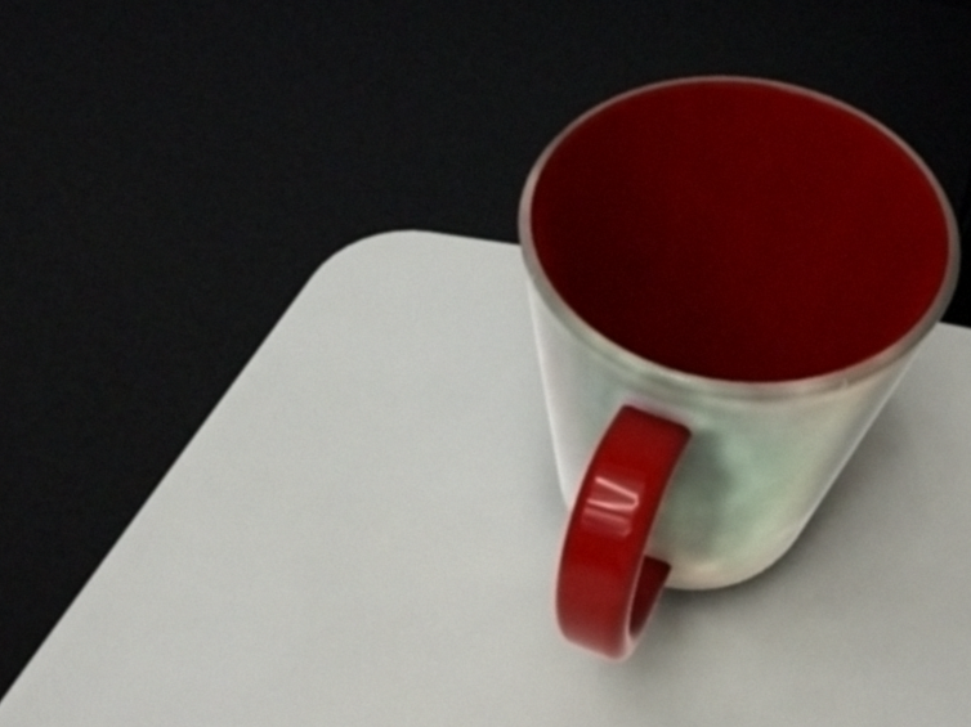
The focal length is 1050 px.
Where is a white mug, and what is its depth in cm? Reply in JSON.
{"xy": [717, 405], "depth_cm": 19.7}
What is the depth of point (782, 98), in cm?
24.0
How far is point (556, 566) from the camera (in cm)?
29.7
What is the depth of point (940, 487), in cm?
30.5
